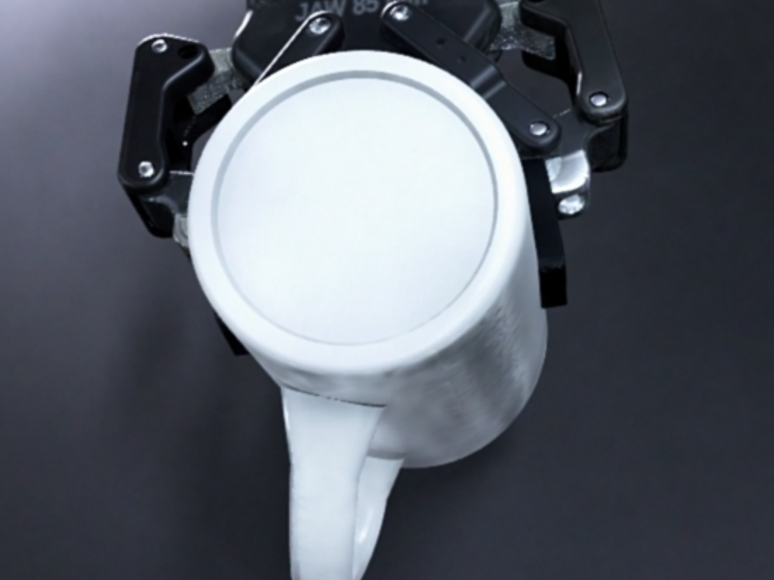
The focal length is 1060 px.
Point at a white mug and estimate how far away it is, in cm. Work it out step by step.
Pixel: (353, 167)
Opposite edges: (250, 352), (537, 262)
Size in pixels = √((537 − 250)² + (352 − 262)²) = 301 px
Physical size ≈ 6.6 cm
Depth = focal length × physical size ÷ size in pixels = 1060 × 6.6 ÷ 301 = 23.2 cm
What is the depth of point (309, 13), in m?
0.324
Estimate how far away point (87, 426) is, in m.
0.388
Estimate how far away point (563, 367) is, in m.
0.376
